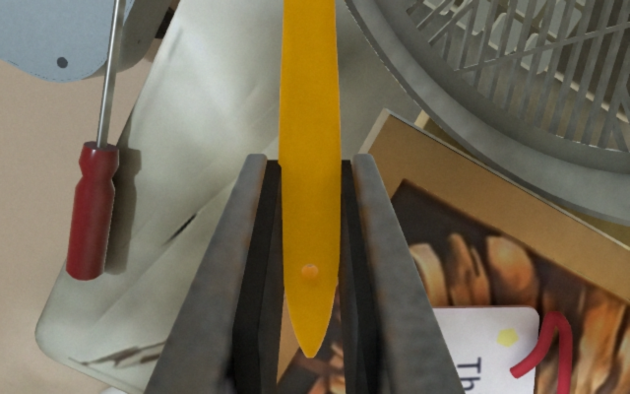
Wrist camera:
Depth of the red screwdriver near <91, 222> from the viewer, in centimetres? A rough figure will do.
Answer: 29cm
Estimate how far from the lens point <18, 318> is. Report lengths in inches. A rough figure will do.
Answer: 44in
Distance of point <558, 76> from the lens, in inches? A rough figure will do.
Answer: 11in
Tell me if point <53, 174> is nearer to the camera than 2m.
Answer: yes
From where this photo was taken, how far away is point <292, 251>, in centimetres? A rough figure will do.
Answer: 11cm
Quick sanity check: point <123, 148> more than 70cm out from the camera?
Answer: no
